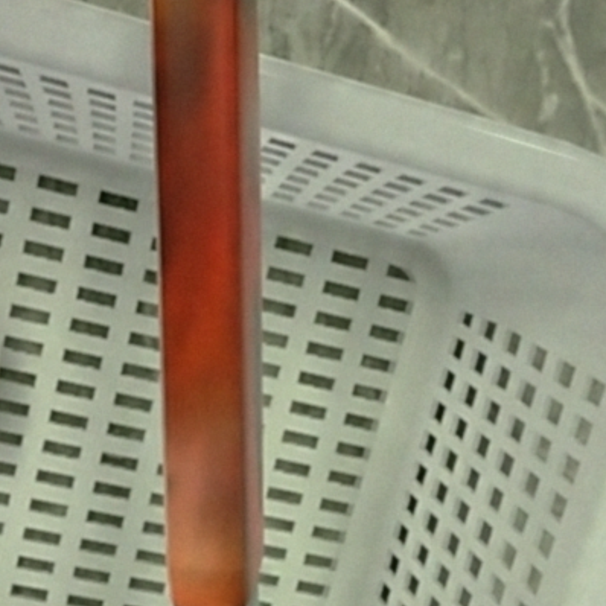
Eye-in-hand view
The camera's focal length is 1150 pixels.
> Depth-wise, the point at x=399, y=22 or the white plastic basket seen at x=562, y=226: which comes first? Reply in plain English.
The nearer one is the white plastic basket seen at x=562, y=226.
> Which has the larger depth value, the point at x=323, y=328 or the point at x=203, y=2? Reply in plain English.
Looks like the point at x=323, y=328.
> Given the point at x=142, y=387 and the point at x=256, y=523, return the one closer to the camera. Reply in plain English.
The point at x=256, y=523 is closer.
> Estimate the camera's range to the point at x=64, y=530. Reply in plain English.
Its depth is about 14.6 inches.
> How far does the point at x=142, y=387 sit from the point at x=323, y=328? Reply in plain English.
About 2.4 inches apart.
